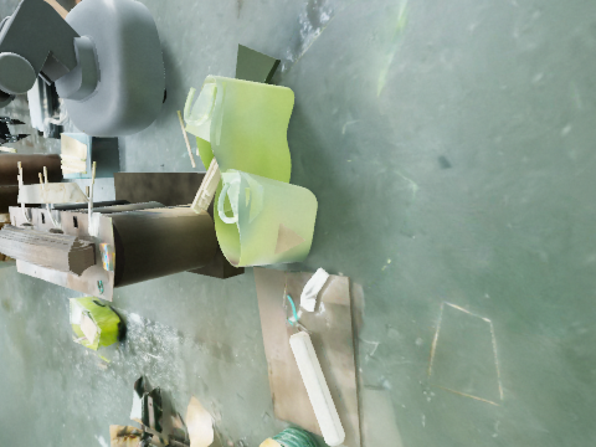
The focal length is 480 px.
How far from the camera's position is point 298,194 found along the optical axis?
157.4 cm

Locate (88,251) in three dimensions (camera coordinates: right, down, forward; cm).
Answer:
(-67.5, 9.0, 155.7)

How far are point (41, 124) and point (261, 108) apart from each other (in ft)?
5.745

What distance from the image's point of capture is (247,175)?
4.547ft

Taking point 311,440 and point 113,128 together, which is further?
point 113,128

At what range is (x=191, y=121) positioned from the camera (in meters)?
1.483

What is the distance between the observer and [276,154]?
1648mm

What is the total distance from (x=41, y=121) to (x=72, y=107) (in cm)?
71.6

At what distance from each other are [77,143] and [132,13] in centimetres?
74.6

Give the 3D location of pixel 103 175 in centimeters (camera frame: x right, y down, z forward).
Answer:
(-95.1, -23.4, 236.2)

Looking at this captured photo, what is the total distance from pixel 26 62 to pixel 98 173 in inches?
27.23

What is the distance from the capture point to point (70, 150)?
7.915ft

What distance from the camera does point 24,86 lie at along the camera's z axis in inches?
67.66

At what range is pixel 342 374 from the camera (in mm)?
1659

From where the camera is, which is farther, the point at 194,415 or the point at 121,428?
the point at 121,428

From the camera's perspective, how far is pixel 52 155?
9.240 ft

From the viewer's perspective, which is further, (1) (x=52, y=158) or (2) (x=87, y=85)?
(1) (x=52, y=158)
